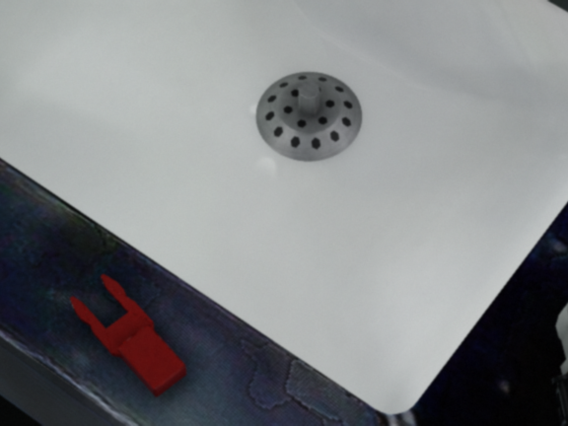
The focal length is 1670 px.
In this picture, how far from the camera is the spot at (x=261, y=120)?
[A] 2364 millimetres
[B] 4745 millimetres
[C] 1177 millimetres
[C] 1177 millimetres
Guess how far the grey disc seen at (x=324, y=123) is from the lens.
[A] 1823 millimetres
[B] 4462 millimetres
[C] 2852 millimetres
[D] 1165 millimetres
[D] 1165 millimetres
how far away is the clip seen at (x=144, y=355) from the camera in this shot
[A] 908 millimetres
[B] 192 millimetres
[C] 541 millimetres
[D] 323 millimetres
[A] 908 millimetres
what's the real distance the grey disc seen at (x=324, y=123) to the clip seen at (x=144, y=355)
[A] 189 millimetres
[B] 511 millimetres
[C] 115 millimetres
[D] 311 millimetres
[D] 311 millimetres
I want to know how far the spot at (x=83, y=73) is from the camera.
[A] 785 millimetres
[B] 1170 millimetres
[B] 1170 millimetres
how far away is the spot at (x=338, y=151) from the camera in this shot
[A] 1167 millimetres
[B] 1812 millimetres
[A] 1167 millimetres
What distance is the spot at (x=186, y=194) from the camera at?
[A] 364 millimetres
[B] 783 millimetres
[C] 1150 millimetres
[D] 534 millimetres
[C] 1150 millimetres
